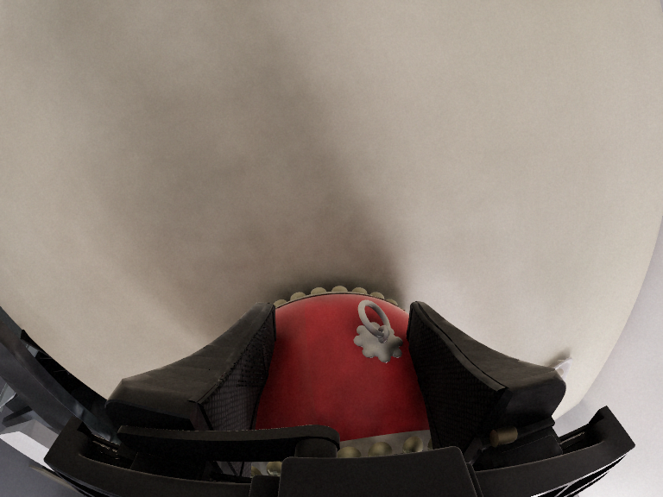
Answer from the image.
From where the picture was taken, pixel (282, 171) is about 13.0 cm away.
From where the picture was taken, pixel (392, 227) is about 15.3 cm away.
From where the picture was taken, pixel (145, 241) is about 13.7 cm away.
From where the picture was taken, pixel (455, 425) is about 6.8 cm away.
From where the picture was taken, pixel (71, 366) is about 18.8 cm away.
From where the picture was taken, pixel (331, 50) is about 10.3 cm away.
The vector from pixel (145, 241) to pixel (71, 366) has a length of 20.7 cm.
